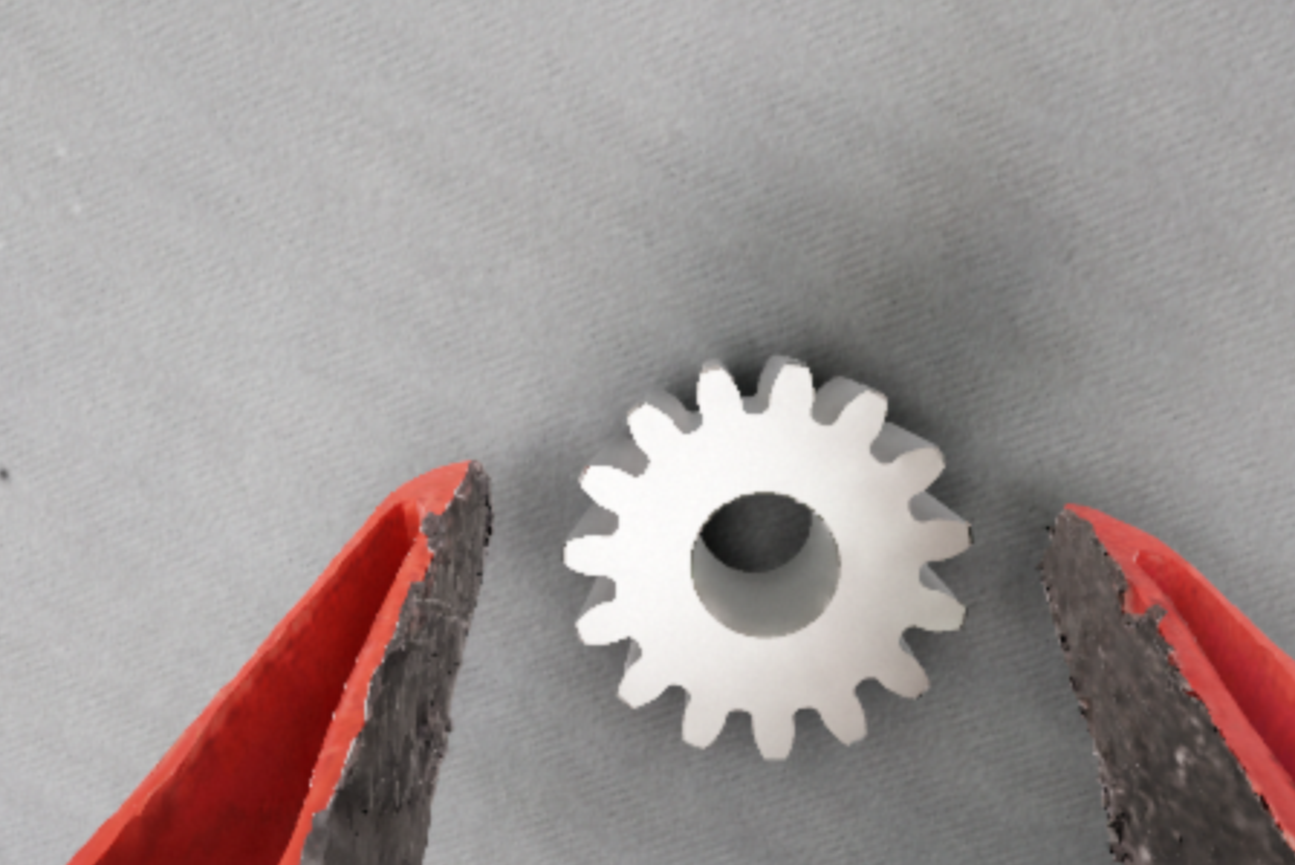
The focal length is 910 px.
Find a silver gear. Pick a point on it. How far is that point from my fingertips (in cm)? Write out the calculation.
Where the fingertips would meet: at (769, 537), depth: about 10.1 cm
Silver gear: at (755, 626), depth: about 9.8 cm
Forward = object depth - fingertip depth = 9.8 - 10.1 = -0.3 cm
Right of the fingertips: about -0.2 cm
Down from the fingertips: about 0.9 cm
Straight-line distance = sqrt(forward^2 + right^2 + down^2) = sqrt((-0.3)^2 + (-0.2)^2 + 0.9^2) = 1.0 cm
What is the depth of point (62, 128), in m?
0.12
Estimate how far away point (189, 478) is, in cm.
12.6
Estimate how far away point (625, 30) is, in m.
0.12
